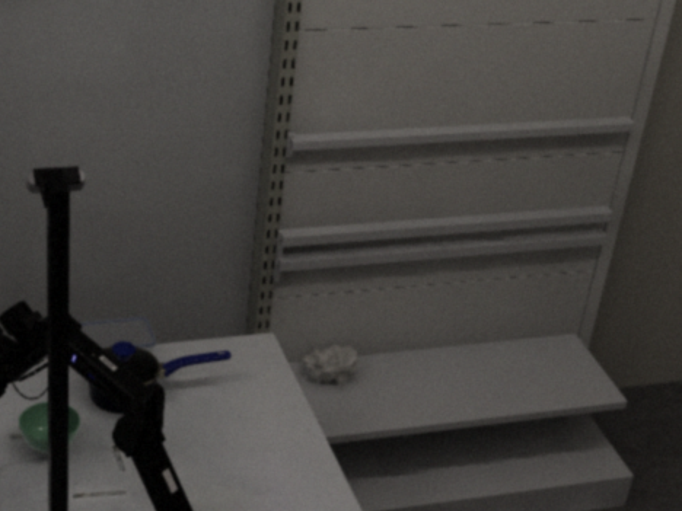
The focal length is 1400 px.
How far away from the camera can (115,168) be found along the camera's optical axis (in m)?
3.595

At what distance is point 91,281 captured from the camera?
375.6cm

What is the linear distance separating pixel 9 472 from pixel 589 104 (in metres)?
1.887

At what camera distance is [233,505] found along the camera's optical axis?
9.521 ft

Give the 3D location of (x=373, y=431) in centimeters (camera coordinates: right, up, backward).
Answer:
(8.9, -47.9, -380.7)

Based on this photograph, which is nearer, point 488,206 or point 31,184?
point 31,184

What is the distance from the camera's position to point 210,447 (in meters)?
3.051

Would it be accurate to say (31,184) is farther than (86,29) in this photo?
No

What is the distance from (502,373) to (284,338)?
0.649m

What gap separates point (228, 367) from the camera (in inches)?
130.13

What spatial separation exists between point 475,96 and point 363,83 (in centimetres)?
32.7

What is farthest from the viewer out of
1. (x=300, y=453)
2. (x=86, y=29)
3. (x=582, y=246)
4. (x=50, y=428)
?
(x=582, y=246)

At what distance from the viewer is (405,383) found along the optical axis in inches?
157.68

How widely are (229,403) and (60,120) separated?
858 millimetres

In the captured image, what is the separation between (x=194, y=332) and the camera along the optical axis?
3.957 metres

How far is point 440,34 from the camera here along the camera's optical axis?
3.602 meters

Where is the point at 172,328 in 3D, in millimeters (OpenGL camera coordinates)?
(-473, -205, -3924)
